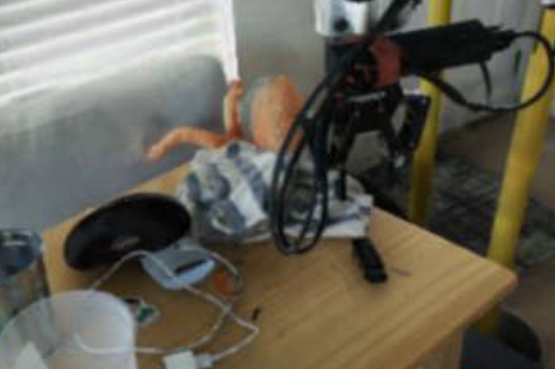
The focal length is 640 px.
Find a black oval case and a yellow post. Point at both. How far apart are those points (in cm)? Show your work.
Black oval case: at (152, 214), depth ≈ 76.0 cm
Yellow post: at (531, 125), depth ≈ 144.4 cm
Offset across the image ≈ 83.3 cm
Depth offset = 144.4 - 76.0 = 68.4 cm
Distance = √(offset across the image² + depth offset²) = √(83.3² + 68.4²) = 107.8 cm
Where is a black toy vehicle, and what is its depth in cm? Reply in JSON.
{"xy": [373, 269], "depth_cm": 73.7}
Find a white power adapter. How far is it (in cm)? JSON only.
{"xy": [186, 368], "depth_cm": 63.2}
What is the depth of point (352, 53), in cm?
43.4
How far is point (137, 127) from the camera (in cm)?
171.2
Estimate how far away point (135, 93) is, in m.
1.696
